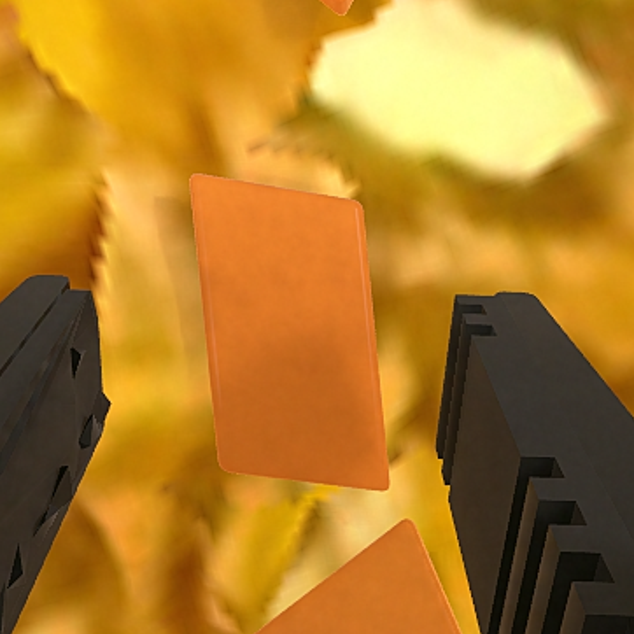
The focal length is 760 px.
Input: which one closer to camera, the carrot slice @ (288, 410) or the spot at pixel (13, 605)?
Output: the spot at pixel (13, 605)
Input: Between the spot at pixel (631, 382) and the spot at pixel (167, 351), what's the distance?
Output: 2 in
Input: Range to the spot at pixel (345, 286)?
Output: 3 in
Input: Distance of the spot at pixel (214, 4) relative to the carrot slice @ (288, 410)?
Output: 2 in
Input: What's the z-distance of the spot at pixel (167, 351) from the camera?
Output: 4 in
